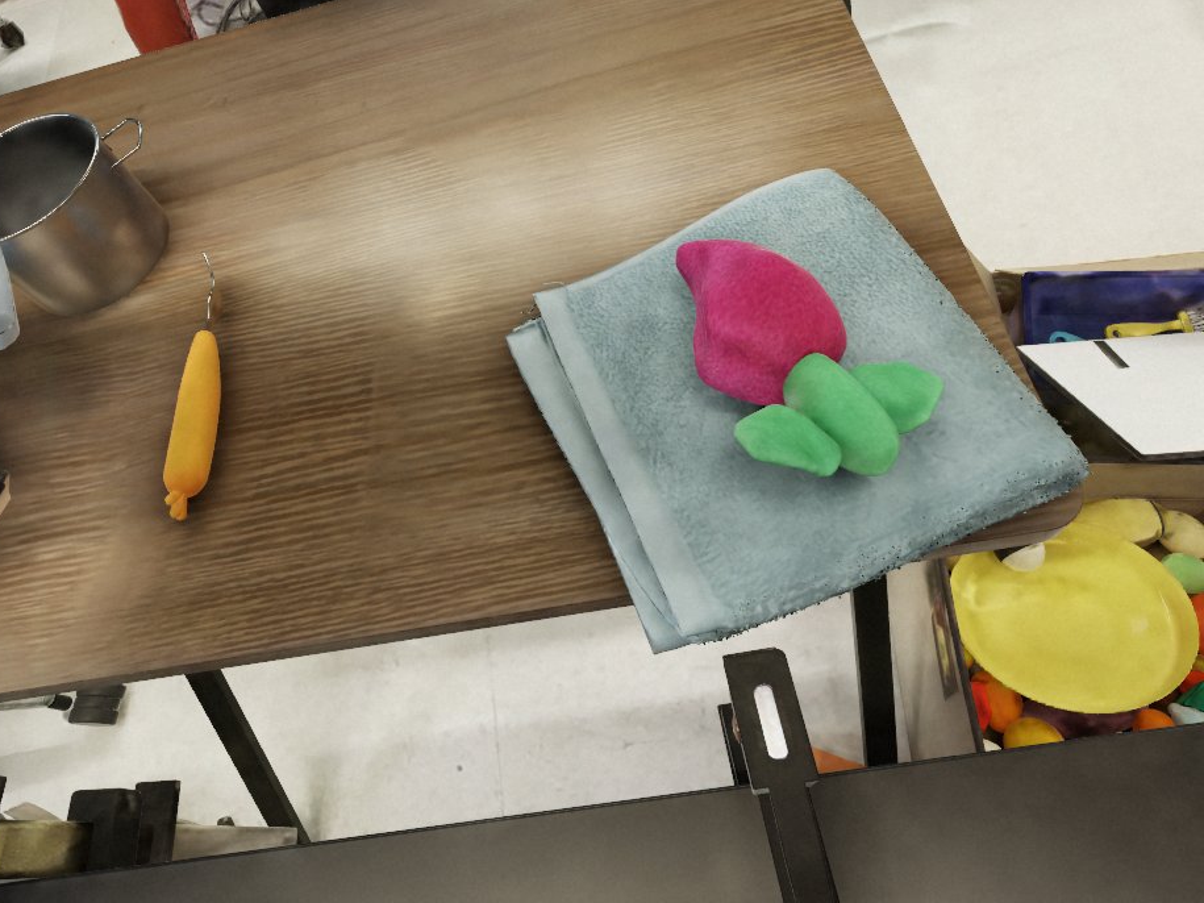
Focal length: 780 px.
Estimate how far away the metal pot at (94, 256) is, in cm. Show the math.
Actual span ≈ 11.2 cm
Opposite edges: (42, 114), (113, 303)
Apparent span = √((113 − 42)² + (303 − 114)²) = 202 px
Distance = focal length × actual span / apparent span = 780 × 11.2 / 202 = 43.2 cm
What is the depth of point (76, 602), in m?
0.357
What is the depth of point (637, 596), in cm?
28.5
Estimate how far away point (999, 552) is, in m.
0.741
